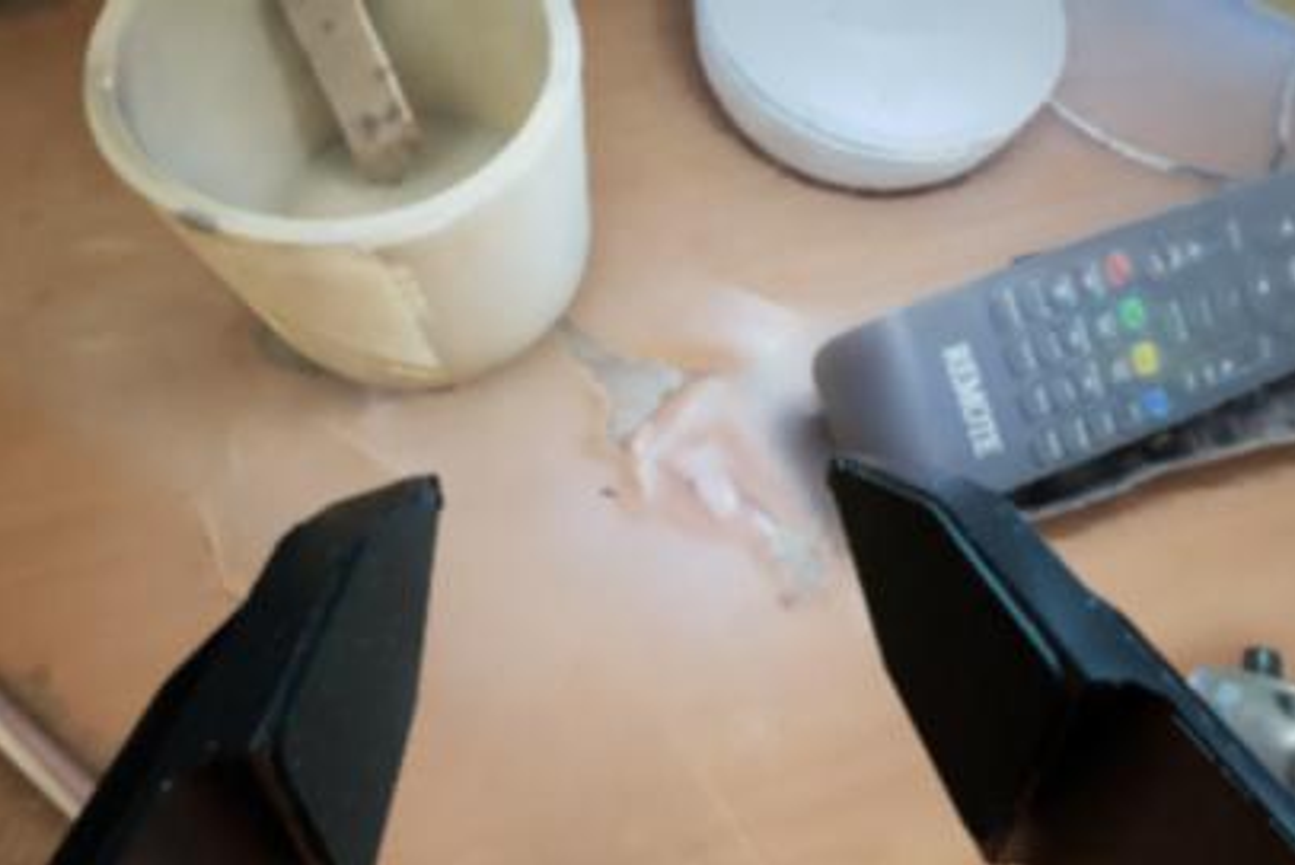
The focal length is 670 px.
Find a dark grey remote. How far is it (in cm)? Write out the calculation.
Pixel: (1111, 352)
Opposite edges: (1131, 220), (1205, 411)
Span in the image = √((1205 − 1131)² + (411 − 220)²) = 205 px
True span ≈ 5.0 cm
Distance from the camera = focal length × true span / span in the image = 670 × 5.0 / 205 = 16.3 cm
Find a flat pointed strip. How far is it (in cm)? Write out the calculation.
Pixel: (362, 62)
Opposite edges: (329, 99), (391, 69)
Span in the image = √((391 − 329)² + (99 − 69)²) = 69 px
True span ≈ 1.9 cm
Distance from the camera = focal length × true span / span in the image = 670 × 1.9 / 69 = 18.4 cm
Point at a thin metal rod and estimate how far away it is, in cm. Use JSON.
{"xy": [1, 716], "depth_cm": 15.3}
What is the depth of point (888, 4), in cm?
20.4
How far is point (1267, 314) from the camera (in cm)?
16.8
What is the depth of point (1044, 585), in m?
0.062
